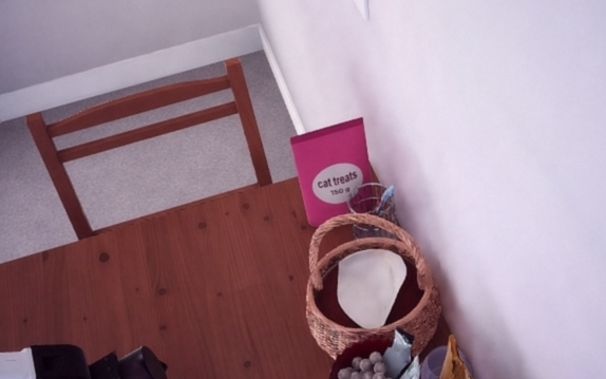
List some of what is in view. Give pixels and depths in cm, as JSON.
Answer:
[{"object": "brown wicker basket", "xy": [314, 324], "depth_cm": 127.4}, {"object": "chair", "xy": [174, 94], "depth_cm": 165.0}]

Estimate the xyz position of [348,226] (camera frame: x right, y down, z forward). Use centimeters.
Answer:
(8.0, 6.5, 151.9)

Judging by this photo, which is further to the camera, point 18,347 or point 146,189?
point 146,189

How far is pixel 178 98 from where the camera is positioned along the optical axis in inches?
65.23

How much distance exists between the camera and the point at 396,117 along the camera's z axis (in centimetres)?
129.1

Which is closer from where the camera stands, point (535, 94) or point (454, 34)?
point (535, 94)

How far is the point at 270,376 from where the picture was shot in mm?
1324

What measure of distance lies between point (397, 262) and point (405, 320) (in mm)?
105

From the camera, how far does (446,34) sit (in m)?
0.915

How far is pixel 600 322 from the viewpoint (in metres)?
0.711

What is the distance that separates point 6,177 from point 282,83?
970mm

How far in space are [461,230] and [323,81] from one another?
3.096 ft

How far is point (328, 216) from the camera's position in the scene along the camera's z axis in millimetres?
1509

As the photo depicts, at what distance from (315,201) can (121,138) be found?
0.427 m

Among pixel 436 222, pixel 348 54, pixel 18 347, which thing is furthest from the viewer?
pixel 348 54

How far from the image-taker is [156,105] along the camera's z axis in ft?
5.426

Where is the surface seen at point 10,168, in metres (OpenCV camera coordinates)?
(-0.985, -0.070, 2.973)

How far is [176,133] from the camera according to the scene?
9.735 feet
